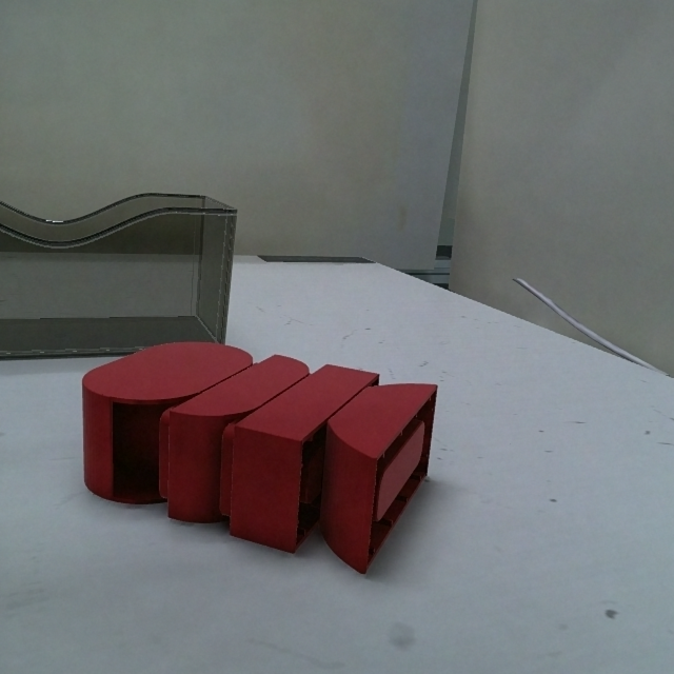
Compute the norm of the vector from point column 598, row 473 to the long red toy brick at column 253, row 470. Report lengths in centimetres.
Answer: 13.2
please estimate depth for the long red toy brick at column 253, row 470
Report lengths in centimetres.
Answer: 18.0
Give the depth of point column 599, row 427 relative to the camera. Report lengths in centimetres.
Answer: 29.0
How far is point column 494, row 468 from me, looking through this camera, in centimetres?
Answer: 24.3
